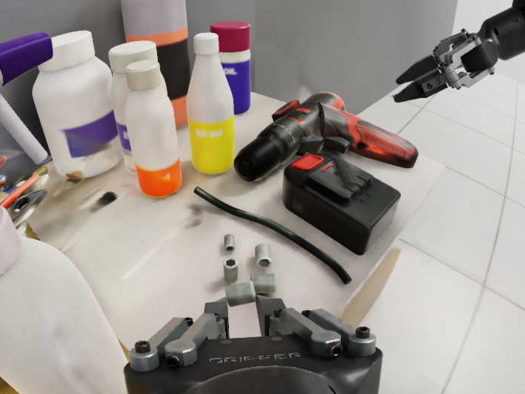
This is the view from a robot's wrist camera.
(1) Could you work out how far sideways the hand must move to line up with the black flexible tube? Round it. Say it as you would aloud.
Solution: Right two inches
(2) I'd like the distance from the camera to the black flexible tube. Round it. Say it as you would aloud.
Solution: Twelve inches
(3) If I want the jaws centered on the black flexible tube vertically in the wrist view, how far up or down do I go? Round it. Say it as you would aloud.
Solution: Up one inch
